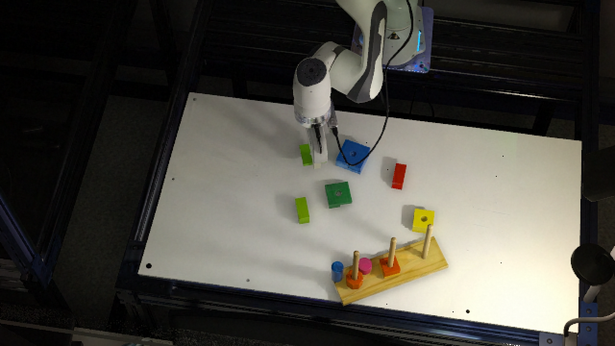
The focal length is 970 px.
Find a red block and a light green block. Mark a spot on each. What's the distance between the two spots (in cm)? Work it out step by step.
Red block: at (396, 185), depth ≈ 246.9 cm
Light green block: at (301, 213), depth ≈ 242.2 cm
Gap in the image plane ≈ 25.2 cm
Depth gap = 246.9 - 242.2 = 4.7 cm
Distance = sqrt(gap in the image plane^2 + depth gap^2) = sqrt(25.2^2 + 4.7^2) = 25.6 cm
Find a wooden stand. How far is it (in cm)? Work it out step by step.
Location: (422, 252)
Edge pixels: (333, 284), (439, 245)
Size in pixels = sqrt((439 - 333)^2 + (284 - 245)^2) = 113 px
Real size ≈ 27.9 cm
Depth = focal length * real size / size in pixels = 970 * 27.9 / 113 = 239.5 cm
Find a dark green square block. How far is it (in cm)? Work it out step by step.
Location: (330, 194)
Edge pixels: (326, 197), (350, 192)
Size in pixels = sqrt((350 - 326)^2 + (197 - 192)^2) = 25 px
Real size ≈ 6.2 cm
Depth = focal length * real size / size in pixels = 970 * 6.2 / 25 = 240.6 cm
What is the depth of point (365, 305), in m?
2.33
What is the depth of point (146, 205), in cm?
249.3
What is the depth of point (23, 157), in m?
2.57
